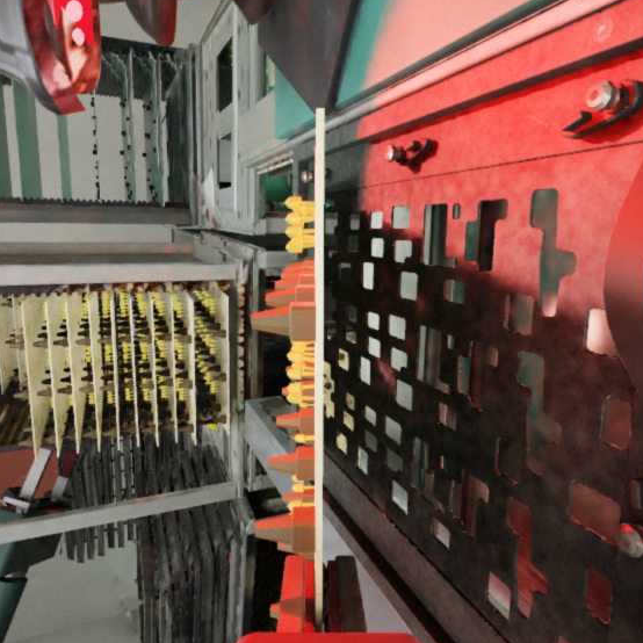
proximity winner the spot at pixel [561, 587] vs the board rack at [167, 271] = The spot at pixel [561, 587].
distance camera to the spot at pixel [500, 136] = 16.4 cm.
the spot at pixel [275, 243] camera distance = 93.6 cm.
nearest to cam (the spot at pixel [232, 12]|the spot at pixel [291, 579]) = The spot at pixel [291, 579].
